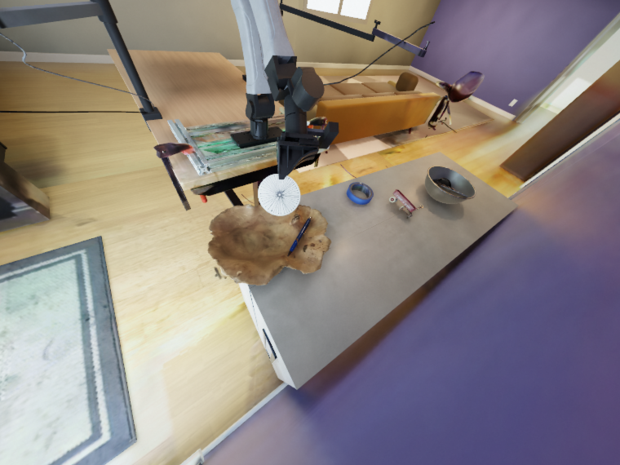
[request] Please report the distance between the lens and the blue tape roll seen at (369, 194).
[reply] That's 704 millimetres.
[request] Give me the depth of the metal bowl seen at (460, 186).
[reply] Close to 798 millimetres.
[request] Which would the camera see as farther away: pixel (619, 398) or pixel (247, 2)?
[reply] Pixel (247, 2) lies farther out.
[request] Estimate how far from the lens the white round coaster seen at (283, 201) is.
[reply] Approximately 470 millimetres.
